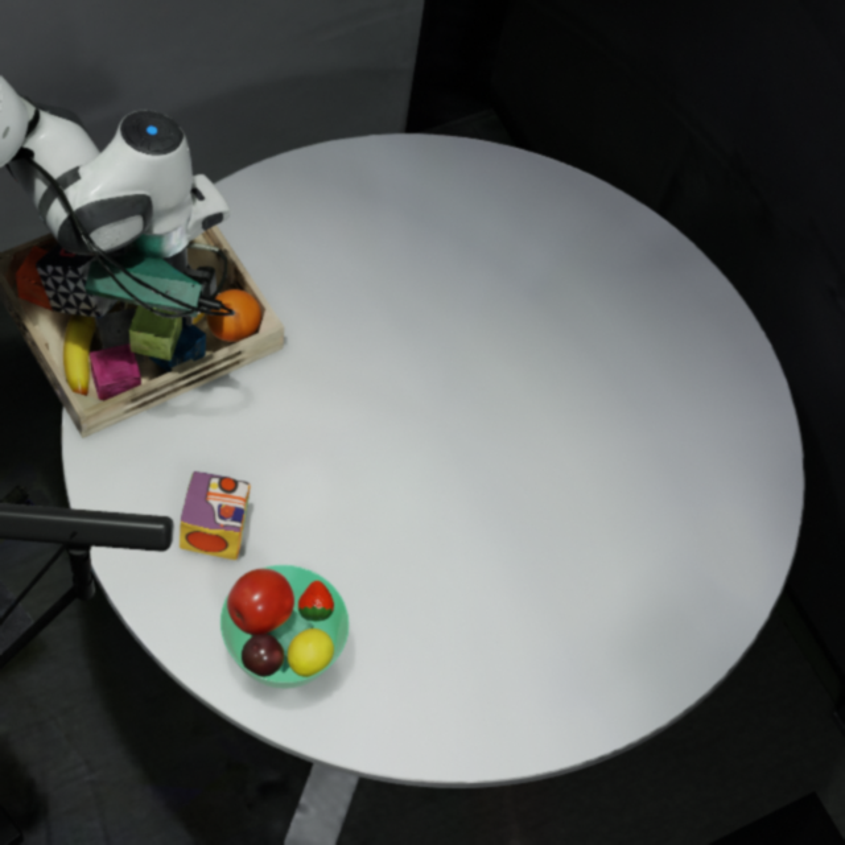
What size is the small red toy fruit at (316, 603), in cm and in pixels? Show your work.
Physical size ≈ 4.9 cm
Edge pixels: (316, 580), (316, 621)
Size in the image = 621 - 580 = 41 px
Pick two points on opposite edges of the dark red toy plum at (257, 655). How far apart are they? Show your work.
Physical size ≈ 4.9 cm
Edge pixels: (241, 655), (283, 655)
Size in the image = 283 - 241 = 42 px
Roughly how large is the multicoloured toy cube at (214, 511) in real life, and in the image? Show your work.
Physical size ≈ 10.2 cm
Edge pixels: (206, 554), (221, 476)
Size in the image = √((221 - 206)² + (554 - 476)²) = 79 px
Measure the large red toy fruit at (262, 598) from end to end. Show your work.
Physical size ≈ 8.0 cm
Edge pixels: (232, 619), (288, 582)
Size in the image = √((288 - 232)² + (619 - 582)²) = 67 px
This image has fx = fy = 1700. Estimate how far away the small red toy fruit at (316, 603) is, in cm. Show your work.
Depth = focal length · physical size / size in the image = 1700 · 4.9 / 41 = 203.2 cm
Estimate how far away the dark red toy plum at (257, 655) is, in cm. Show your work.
Depth = focal length · physical size / size in the image = 1700 · 4.9 / 42 = 198.3 cm
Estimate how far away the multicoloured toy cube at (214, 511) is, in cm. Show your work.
Depth = focal length · physical size / size in the image = 1700 · 10.2 / 79 = 219.5 cm
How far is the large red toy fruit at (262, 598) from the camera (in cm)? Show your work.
Depth = focal length · physical size / size in the image = 1700 · 8.0 / 67 = 203.0 cm
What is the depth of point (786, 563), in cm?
223.4
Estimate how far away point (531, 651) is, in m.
2.13
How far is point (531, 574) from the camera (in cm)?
218.1
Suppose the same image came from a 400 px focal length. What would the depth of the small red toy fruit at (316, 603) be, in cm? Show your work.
Depth = focal length · physical size / size in the image = 400 · 4.9 / 41 = 47.8 cm
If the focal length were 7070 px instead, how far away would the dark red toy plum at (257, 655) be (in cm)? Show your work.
Depth = focal length · physical size / size in the image = 7070 · 4.9 / 42 = 824.8 cm
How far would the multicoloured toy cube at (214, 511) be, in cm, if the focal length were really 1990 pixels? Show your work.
Depth = focal length · physical size / size in the image = 1990 · 10.2 / 79 = 256.9 cm
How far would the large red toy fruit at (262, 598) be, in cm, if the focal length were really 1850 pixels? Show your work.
Depth = focal length · physical size / size in the image = 1850 · 8.0 / 67 = 220.9 cm
